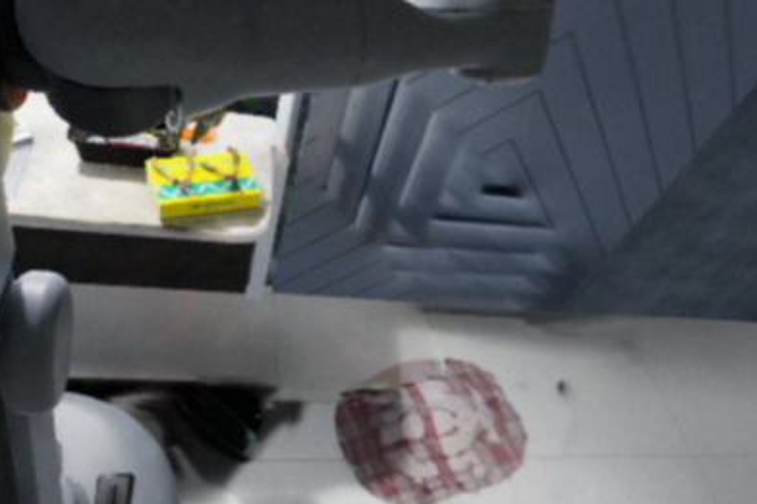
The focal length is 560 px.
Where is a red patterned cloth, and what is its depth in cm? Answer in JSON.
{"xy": [381, 425], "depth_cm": 145.4}
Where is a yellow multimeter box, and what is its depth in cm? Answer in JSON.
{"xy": [203, 188], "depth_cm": 100.9}
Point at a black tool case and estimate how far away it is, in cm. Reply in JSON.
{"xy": [136, 157], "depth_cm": 104.2}
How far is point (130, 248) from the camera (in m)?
1.459
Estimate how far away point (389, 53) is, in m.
0.453
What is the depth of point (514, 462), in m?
1.480
